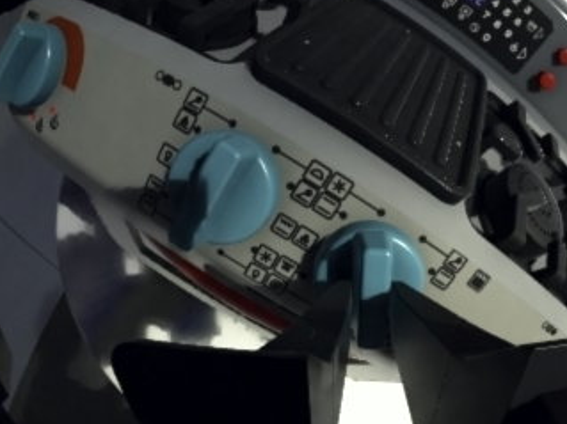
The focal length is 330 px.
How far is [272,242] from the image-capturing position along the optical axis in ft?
0.400

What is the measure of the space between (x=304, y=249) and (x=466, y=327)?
0.068 metres

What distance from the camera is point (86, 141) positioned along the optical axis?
12.5 cm

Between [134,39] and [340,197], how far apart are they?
0.350 feet

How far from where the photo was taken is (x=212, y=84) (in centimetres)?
11.5

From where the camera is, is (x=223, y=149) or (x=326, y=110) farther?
(x=326, y=110)

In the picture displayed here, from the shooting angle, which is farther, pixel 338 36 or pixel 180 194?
pixel 338 36

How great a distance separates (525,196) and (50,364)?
1.675 metres

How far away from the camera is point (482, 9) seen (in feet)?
0.597

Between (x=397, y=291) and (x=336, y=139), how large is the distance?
59 mm

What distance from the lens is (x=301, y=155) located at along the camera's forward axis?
0.113 metres

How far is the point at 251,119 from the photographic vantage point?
0.369 feet

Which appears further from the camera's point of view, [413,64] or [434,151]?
[413,64]

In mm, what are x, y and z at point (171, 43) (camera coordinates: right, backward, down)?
(-48, -119, -69)

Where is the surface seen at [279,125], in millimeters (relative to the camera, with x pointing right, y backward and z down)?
(-2, -114, -31)

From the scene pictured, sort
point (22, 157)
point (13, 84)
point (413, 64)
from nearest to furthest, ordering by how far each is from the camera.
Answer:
point (13, 84)
point (413, 64)
point (22, 157)

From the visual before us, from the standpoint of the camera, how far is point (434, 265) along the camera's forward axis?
114 mm

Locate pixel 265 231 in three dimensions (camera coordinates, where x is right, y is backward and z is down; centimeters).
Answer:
(-0.7, -12.1, 0.7)

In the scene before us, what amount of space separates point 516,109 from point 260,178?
0.557 feet

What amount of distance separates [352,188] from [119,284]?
15.78 inches

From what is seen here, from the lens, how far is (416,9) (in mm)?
202

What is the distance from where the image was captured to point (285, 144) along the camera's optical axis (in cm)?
11.3

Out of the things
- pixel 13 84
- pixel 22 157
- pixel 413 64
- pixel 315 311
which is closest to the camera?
pixel 315 311
